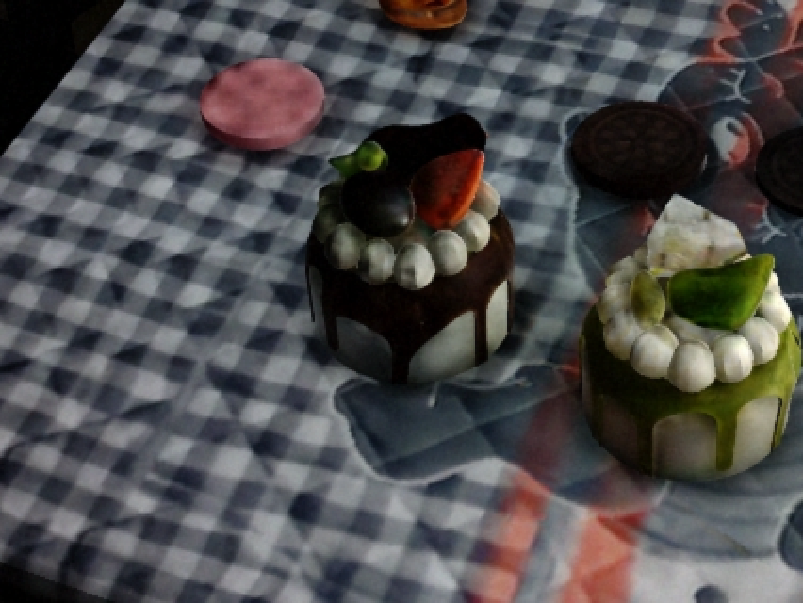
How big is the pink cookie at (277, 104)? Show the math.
Physical size ≈ 4.6 cm
Opposite edges: (200, 104), (324, 104)
Size in pixels = 324 − 200 = 124 px
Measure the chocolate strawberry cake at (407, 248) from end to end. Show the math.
Physical size ≈ 8.4 cm
Opposite edges: (385, 126), (431, 382)
Size in pixels = √((431 − 385)² + (382 − 126)²) = 260 px
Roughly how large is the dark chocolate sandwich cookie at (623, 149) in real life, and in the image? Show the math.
Physical size ≈ 4.8 cm
Opposite edges: (571, 149), (706, 149)
Size in pixels = 706 − 571 = 135 px
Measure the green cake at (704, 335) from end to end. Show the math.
Physical size ≈ 7.5 cm
Opposite edges: (637, 470), (746, 252)
Size in pixels = √((746 − 637)² + (470 − 252)²) = 244 px
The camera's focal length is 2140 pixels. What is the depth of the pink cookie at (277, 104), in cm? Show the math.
Distance from the camera = focal length × physical size ÷ size in pixels = 2140 × 4.6 ÷ 124 = 79.4 cm
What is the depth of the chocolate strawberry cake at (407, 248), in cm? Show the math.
Distance from the camera = focal length × physical size ÷ size in pixels = 2140 × 8.4 ÷ 260 = 69.1 cm
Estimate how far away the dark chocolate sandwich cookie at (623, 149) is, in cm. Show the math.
Distance from the camera = focal length × physical size ÷ size in pixels = 2140 × 4.8 ÷ 135 = 76.1 cm
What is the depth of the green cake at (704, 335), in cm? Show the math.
Distance from the camera = focal length × physical size ÷ size in pixels = 2140 × 7.5 ÷ 244 = 65.8 cm
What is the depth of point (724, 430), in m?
0.642
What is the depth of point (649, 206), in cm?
74.6
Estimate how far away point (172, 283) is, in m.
0.733
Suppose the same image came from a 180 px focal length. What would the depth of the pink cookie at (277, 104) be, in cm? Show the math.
Distance from the camera = focal length × physical size ÷ size in pixels = 180 × 4.6 ÷ 124 = 6.7 cm
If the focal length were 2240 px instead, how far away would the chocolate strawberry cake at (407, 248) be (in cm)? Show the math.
Distance from the camera = focal length × physical size ÷ size in pixels = 2240 × 8.4 ÷ 260 = 72.4 cm
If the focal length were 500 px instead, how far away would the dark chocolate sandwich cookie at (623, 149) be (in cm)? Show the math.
Distance from the camera = focal length × physical size ÷ size in pixels = 500 × 4.8 ÷ 135 = 17.8 cm
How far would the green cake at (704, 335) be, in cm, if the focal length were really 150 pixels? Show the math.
Distance from the camera = focal length × physical size ÷ size in pixels = 150 × 7.5 ÷ 244 = 4.6 cm
